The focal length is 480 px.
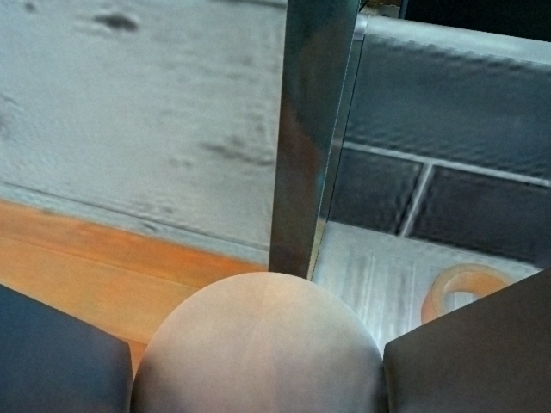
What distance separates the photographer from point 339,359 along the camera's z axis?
0.07m

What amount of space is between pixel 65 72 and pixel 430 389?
0.15 m

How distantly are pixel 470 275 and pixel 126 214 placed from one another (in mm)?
150

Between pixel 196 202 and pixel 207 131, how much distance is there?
40mm

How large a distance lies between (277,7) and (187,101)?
0.05 m

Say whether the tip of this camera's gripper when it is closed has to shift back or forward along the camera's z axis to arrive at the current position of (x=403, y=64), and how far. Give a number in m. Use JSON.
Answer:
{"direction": "forward", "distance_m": 0.088}

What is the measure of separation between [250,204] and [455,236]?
9.7 centimetres

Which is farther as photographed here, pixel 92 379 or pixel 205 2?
pixel 205 2

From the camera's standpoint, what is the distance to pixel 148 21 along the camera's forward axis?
139 millimetres

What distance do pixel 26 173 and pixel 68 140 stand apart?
0.132 ft

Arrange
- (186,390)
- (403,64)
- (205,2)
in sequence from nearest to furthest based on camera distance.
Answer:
(186,390)
(205,2)
(403,64)

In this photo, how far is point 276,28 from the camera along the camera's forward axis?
0.13 meters

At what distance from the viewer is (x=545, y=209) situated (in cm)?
19.4

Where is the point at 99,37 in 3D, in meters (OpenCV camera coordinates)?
(-0.055, -0.052, 0.147)

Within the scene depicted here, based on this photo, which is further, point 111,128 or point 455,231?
point 455,231

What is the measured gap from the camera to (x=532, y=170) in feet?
0.60

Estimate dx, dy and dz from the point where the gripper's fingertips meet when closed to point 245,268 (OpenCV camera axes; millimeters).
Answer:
(-9, 1, 138)

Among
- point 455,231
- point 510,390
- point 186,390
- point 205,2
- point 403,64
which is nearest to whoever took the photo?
point 510,390

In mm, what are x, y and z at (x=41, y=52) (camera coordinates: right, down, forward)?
(-78, -51, 157)

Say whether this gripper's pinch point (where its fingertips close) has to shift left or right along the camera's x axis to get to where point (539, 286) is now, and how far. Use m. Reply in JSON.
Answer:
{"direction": "right", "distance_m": 0.023}

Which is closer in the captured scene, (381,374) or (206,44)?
(381,374)

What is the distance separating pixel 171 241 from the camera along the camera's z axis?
22.0 centimetres

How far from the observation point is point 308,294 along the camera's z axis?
7.3 centimetres

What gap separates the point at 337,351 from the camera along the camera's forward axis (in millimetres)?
67

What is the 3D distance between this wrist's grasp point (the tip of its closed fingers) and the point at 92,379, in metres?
0.03

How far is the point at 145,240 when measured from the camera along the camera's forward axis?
221 mm

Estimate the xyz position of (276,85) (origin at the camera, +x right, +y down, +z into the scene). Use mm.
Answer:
(0, -36, 143)
